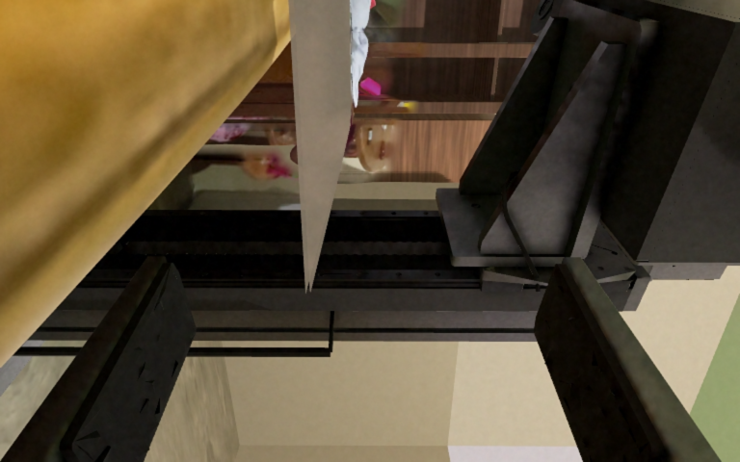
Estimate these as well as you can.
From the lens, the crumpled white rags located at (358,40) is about one hundred thirty-three centimetres away.
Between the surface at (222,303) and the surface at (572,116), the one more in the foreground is the surface at (572,116).
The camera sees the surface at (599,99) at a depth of thirty-five centimetres.
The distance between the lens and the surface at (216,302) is forty-six centimetres.
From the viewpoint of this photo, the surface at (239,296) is forty-six centimetres away.
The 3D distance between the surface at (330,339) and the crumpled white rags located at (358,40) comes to one hundred ten centimetres.
